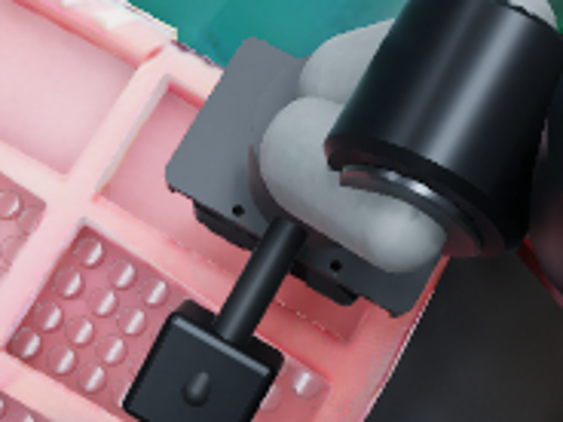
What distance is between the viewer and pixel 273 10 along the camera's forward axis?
1.708 feet

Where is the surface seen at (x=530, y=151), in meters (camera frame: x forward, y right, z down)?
(0.258, 0.061, -0.014)

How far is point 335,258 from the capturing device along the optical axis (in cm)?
37.2

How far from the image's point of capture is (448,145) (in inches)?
9.89

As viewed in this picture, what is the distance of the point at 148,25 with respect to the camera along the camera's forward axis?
0.484 m

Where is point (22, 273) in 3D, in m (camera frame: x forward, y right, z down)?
(0.454, -0.113, 0.027)

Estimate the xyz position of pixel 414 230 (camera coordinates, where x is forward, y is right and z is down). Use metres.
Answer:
(0.264, 0.033, 0.005)

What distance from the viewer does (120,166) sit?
491 millimetres

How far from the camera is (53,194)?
0.461 m

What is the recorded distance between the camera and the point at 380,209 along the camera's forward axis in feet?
0.875

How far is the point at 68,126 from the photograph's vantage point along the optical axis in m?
0.494

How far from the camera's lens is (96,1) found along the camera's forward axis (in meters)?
0.486

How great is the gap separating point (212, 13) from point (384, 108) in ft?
0.903
